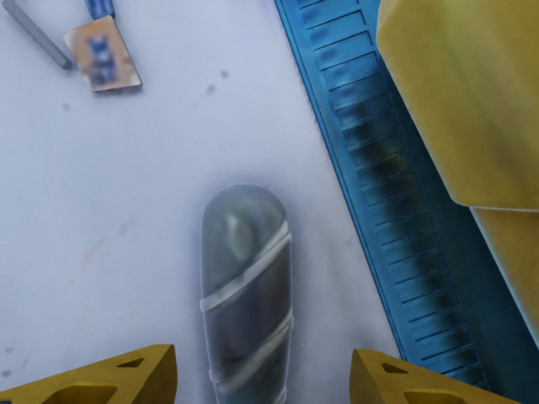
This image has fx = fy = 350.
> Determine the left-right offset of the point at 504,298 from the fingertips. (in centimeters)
7.5 cm to the right.
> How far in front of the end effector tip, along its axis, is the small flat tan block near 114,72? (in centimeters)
4.4 cm.
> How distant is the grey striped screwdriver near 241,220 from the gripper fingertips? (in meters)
0.036 m.
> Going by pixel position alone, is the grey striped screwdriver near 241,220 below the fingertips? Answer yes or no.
No.
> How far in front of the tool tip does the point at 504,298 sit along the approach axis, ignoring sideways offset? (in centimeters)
2.5 cm.
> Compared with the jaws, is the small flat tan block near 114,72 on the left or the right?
Left.
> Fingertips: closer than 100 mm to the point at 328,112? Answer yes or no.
Yes.
